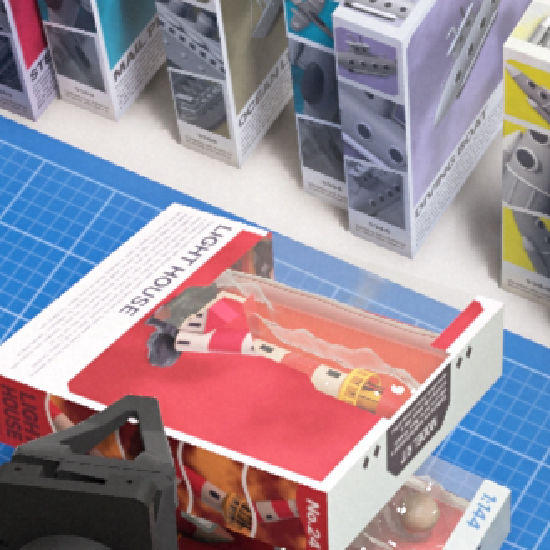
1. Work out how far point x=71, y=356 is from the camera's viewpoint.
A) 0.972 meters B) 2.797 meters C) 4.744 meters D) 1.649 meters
A
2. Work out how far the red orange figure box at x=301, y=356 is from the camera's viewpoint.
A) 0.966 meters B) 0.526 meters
A
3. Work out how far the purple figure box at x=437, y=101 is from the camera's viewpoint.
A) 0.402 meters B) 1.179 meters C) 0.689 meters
B
